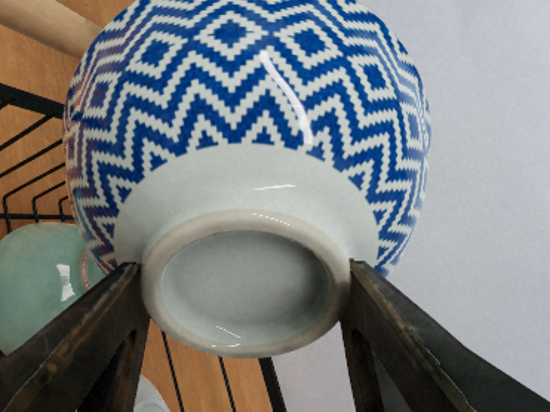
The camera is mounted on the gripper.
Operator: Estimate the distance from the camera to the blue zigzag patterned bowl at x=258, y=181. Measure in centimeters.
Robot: About 8.2 centimeters.
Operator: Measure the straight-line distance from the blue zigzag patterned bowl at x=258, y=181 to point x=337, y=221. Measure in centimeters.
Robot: It comes to 2.0 centimeters.
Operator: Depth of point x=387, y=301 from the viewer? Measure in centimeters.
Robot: Close to 7.4 centimeters.
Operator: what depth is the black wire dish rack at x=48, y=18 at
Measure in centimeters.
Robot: Looks like 15.6 centimeters.
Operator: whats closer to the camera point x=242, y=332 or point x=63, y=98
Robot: Point x=242, y=332, by the look of it.
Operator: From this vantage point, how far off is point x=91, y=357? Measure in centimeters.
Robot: About 6.3 centimeters from the camera.
